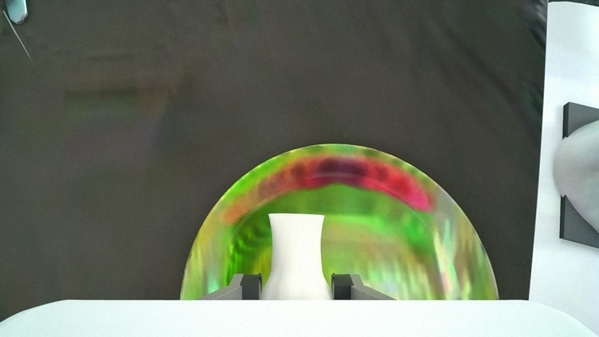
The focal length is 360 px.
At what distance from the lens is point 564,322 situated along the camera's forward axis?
122 mm

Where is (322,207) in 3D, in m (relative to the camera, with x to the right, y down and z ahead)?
(0.016, 0.026, 0.244)

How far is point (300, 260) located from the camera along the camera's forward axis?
181mm

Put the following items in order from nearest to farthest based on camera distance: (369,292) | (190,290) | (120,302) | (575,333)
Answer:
(575,333), (120,302), (369,292), (190,290)

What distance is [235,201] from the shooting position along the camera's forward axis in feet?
0.756

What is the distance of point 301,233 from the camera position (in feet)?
0.639

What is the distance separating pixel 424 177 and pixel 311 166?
0.073 metres

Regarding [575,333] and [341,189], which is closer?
[575,333]

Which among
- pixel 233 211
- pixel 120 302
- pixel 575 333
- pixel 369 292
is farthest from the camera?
pixel 233 211

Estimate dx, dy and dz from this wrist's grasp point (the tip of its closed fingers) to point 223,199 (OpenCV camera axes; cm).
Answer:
(-4.6, -4.3, 3.4)

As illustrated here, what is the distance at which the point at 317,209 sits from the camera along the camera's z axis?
0.243m

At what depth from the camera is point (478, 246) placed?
22.0cm

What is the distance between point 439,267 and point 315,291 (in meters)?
0.105

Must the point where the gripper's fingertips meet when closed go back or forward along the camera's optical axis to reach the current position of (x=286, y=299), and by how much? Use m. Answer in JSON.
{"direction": "back", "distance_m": 0.027}

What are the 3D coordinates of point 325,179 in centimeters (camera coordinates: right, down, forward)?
(1.8, 0.7, 24.7)

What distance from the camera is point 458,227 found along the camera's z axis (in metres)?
0.227

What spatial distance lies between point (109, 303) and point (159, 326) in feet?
0.097

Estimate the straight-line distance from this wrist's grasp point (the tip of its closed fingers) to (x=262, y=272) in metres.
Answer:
0.045

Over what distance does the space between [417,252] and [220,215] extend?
0.129 meters

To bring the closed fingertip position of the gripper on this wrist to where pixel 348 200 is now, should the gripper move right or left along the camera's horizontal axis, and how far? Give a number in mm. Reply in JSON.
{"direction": "right", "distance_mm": 35}

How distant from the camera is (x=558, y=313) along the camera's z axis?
12.8 centimetres

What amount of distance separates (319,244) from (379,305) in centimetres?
6.5

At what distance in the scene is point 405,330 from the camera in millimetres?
118

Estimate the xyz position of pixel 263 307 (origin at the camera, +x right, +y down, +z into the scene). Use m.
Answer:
(-0.013, 0.051, 0.133)

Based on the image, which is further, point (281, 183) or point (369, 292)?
point (281, 183)

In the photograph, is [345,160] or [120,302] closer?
[120,302]

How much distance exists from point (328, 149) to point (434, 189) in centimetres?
7.3
